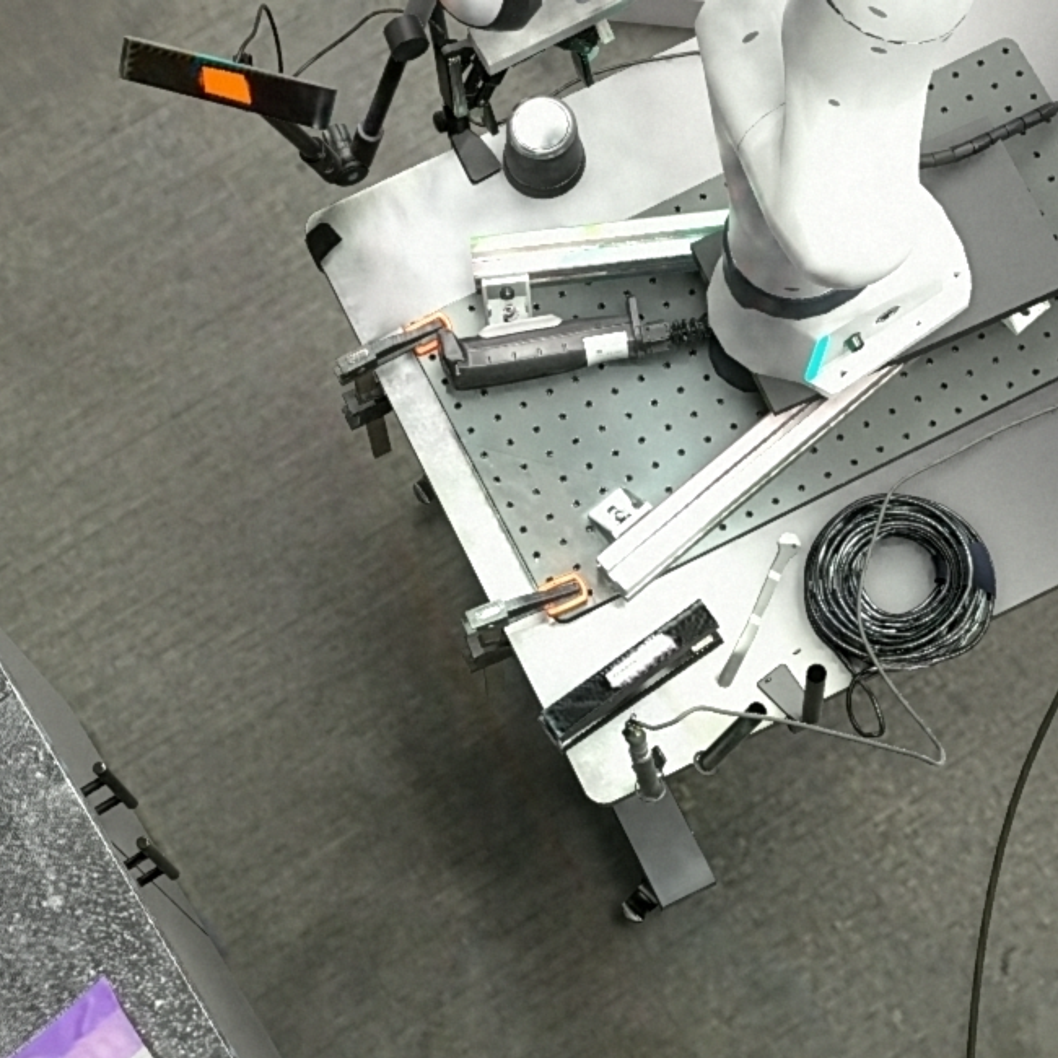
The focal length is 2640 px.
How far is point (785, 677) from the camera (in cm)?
222.3
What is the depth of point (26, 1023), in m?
2.093
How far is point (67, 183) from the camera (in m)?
3.234
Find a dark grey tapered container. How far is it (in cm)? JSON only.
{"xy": [528, 161], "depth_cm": 230.0}
